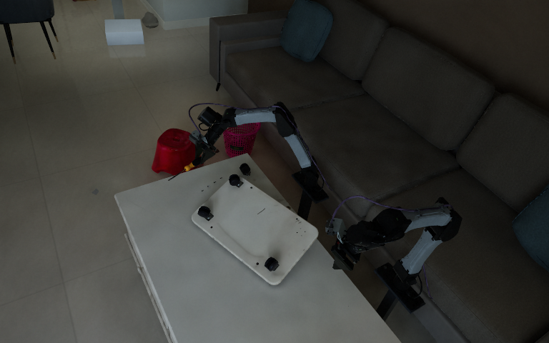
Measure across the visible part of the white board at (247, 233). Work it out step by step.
Physical size ≈ 29.9 cm
Edge pixels: (232, 253), (275, 200)
Size in the image = √((275 − 232)² + (253 − 200)²) = 68 px
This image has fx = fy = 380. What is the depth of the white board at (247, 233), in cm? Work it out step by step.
Depth = focal length × physical size / size in the image = 380 × 29.9 / 68 = 167.1 cm
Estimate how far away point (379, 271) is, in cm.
155.1
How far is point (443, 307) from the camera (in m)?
1.592
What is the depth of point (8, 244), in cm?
196.4
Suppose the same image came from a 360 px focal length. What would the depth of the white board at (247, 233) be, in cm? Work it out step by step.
Depth = focal length × physical size / size in the image = 360 × 29.9 / 68 = 158.3 cm
